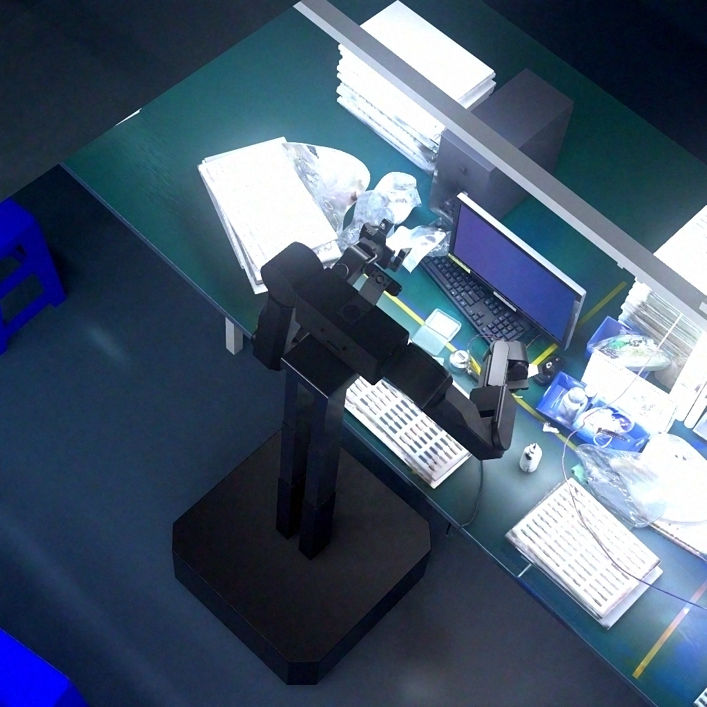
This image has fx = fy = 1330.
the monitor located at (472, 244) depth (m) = 3.7
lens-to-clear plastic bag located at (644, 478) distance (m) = 3.5
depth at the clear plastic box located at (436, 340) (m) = 3.7
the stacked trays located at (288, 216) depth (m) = 3.8
